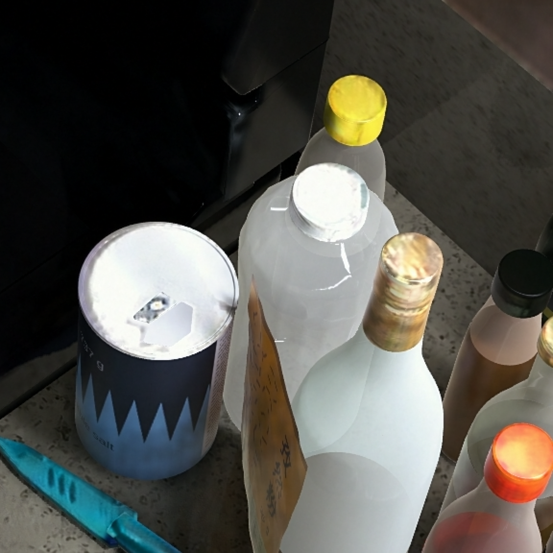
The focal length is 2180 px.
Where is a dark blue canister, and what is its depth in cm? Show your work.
Pixel: (150, 315)
Endpoints: (76, 349), (229, 352)
Size in pixels = √((229 − 76)² + (352 − 349)²) = 153 px
Real size ≈ 8.3 cm
Depth = focal length × real size ÷ size in pixels = 2180 × 8.3 ÷ 153 = 118.3 cm
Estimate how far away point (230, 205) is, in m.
1.301
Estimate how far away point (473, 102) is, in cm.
125.9
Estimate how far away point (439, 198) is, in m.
1.345
